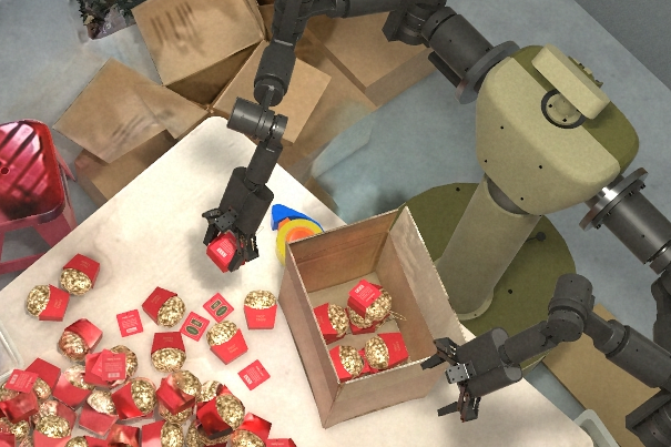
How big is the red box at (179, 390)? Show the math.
Real span: about 8.8 cm
Edge pixels: (164, 406), (195, 376)
Apparent span = sqrt((195 - 164)^2 + (406 - 376)^2) = 43 px
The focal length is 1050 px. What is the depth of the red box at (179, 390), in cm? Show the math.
Depth = focal length * real span / apparent span = 1050 * 8.8 / 43 = 214.9 cm
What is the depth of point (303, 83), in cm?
306.7
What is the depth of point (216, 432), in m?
2.108
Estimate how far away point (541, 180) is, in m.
2.056
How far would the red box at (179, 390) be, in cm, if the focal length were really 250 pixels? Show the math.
Depth = focal length * real span / apparent span = 250 * 8.8 / 43 = 51.2 cm
